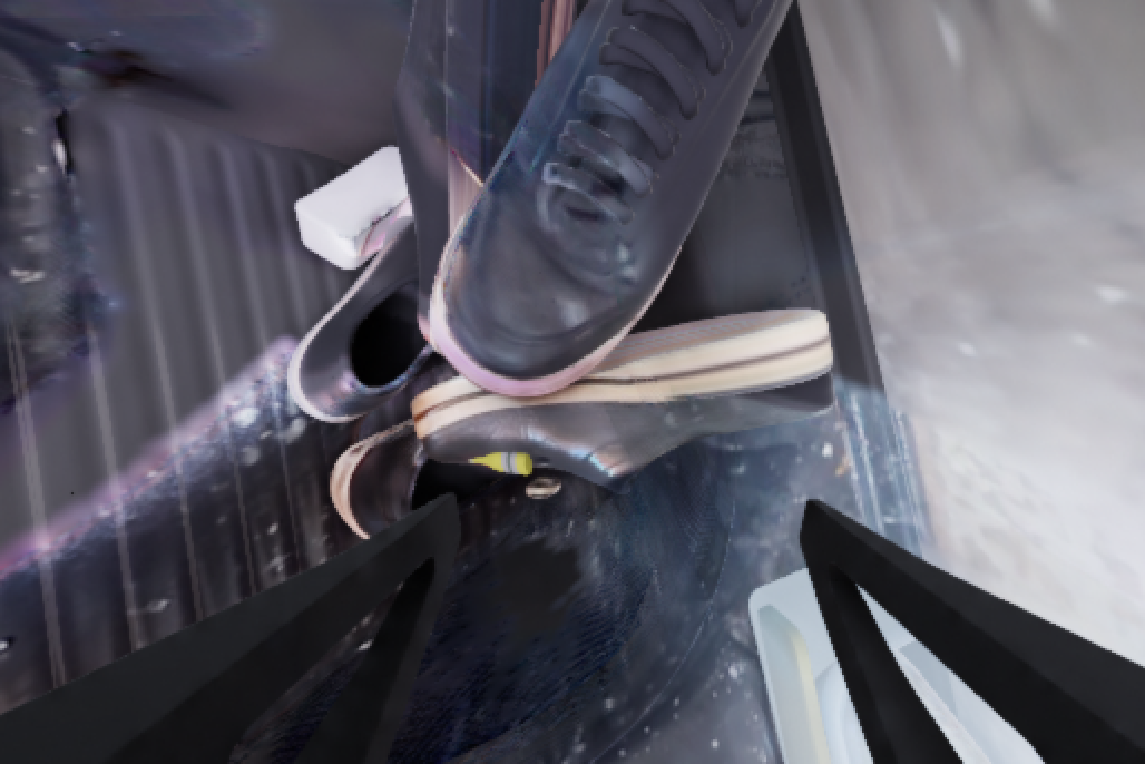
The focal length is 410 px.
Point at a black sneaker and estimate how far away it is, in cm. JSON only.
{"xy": [640, 101], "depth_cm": 14.5}
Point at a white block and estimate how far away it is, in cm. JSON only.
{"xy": [375, 214], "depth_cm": 29.2}
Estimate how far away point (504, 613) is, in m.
0.291
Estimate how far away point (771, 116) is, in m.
0.272
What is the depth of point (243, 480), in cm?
24.7
